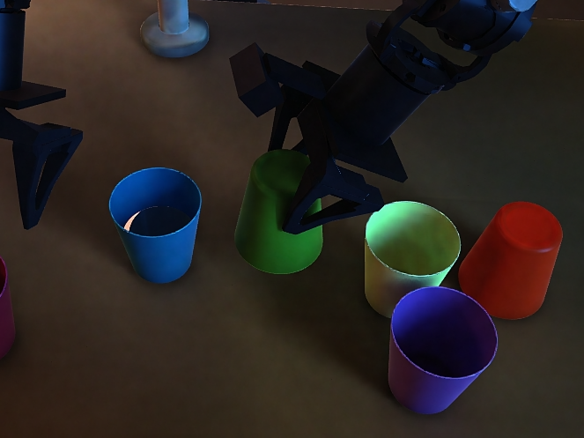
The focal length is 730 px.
Question: To grasp the blue plastic cup near (161, 208), what opening width is needed? Round it.
Answer: 7 cm

Question: What distance separates the red plastic cup near (527, 241) from the camera? Round it.
Answer: 59 cm

Question: How much jaw opening does the purple plastic cup near (423, 382) require? Round it.
Answer: 10 cm

